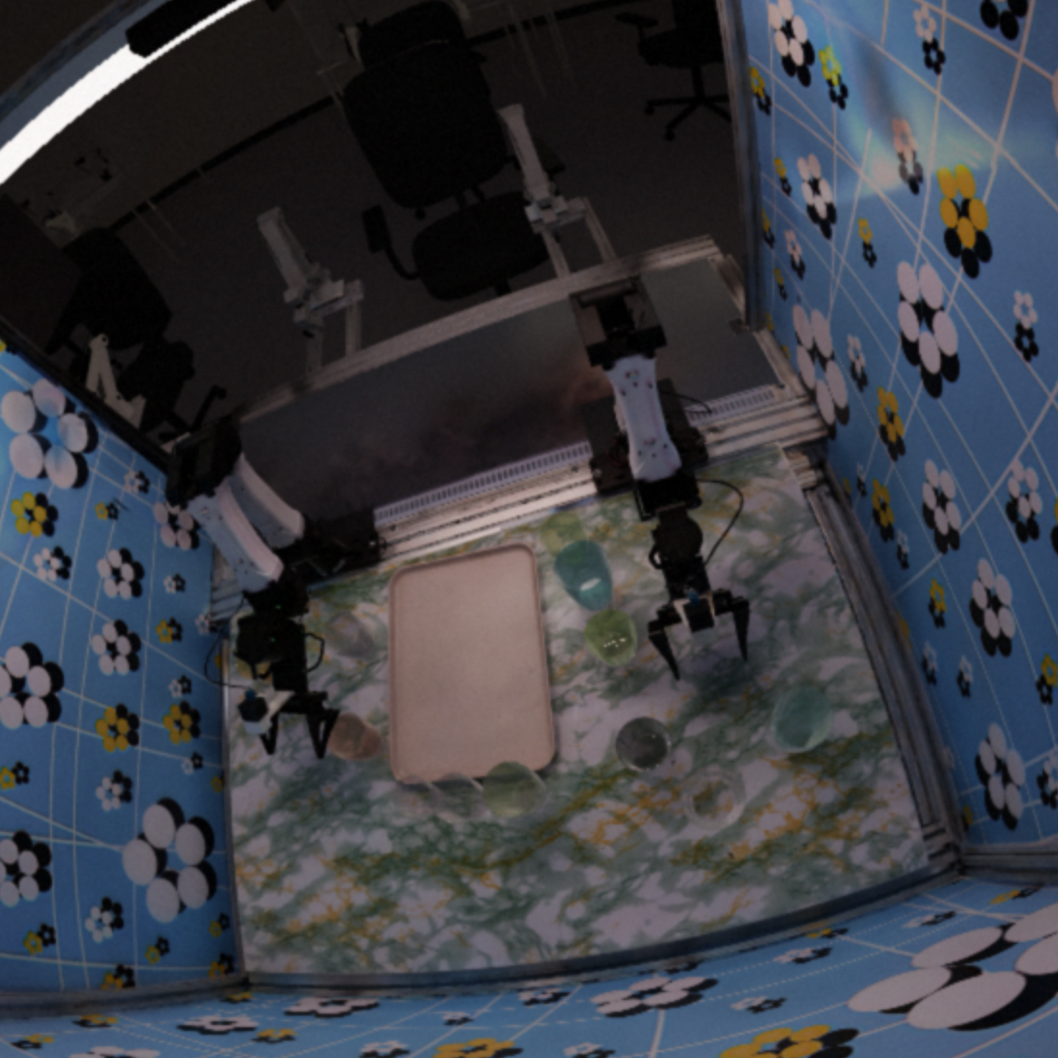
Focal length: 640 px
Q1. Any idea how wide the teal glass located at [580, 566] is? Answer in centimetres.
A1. 10.5

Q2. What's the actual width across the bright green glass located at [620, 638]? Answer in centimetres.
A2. 8.2

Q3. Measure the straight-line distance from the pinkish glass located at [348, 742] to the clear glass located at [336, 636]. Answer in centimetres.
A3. 18.5

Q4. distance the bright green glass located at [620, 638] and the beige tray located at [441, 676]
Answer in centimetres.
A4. 29.6

